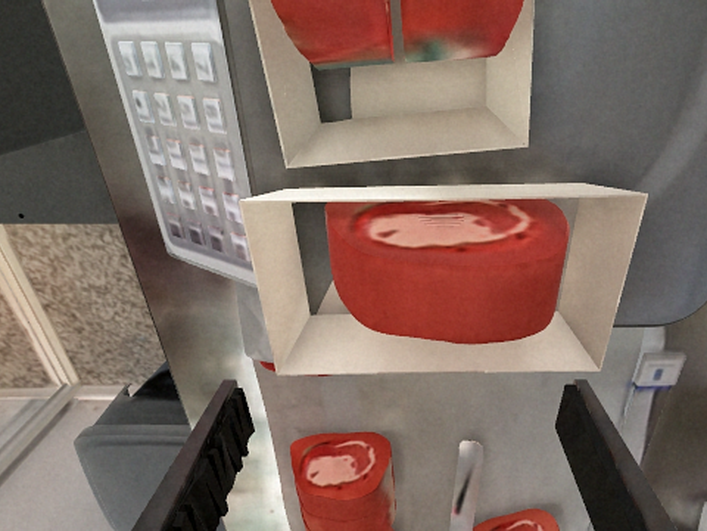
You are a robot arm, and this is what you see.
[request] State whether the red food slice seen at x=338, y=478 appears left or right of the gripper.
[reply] Left.
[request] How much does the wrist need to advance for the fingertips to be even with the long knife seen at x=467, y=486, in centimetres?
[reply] 17.8 cm.
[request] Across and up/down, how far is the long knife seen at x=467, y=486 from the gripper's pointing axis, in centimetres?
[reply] Right 6.4 cm, down 30.9 cm.
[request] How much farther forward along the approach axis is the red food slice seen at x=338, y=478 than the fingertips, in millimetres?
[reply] 138 mm.
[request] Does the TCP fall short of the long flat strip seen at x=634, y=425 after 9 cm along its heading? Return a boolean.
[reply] True
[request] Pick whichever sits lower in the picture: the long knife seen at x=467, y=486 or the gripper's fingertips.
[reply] The long knife seen at x=467, y=486.
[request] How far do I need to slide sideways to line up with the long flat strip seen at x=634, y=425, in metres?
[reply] Right 0.220 m.
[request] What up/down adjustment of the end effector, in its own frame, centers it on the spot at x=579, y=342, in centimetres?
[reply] Down 2.5 cm.
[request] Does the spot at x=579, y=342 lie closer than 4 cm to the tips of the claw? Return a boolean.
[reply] False
